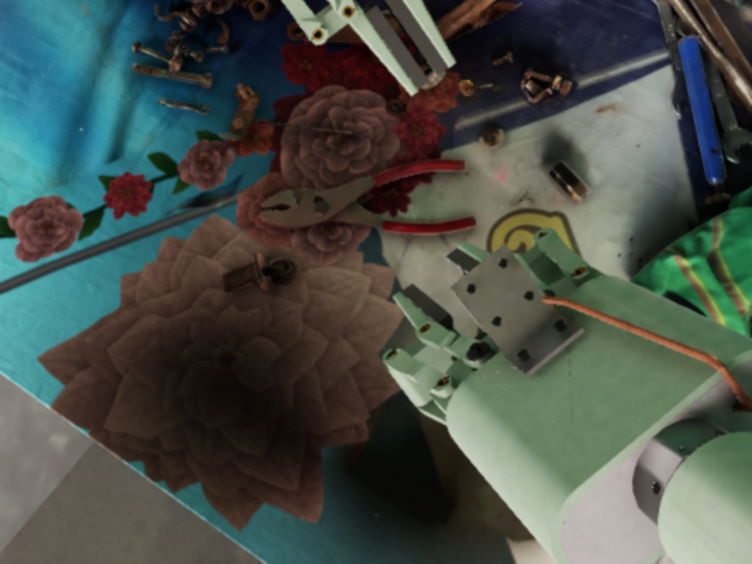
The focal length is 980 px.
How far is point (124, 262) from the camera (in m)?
0.770
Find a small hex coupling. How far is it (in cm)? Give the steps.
Position in the image: (566, 179)
Edge pixels: (554, 165), (585, 196)
Size in the image = sqrt((585 - 554)**2 + (196 - 165)**2) = 44 px
Physical size ~ 3.3 cm
Distance from the camera = focal length * physical size / size in the image = 980 * 3.3 / 44 = 73.5 cm
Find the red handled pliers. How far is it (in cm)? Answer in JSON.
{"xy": [317, 201], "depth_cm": 75.7}
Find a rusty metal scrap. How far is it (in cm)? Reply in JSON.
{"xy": [456, 18], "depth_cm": 78.3}
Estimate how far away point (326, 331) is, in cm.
74.2
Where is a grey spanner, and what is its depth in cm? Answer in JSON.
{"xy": [731, 135], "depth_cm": 74.5}
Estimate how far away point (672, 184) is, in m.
0.745
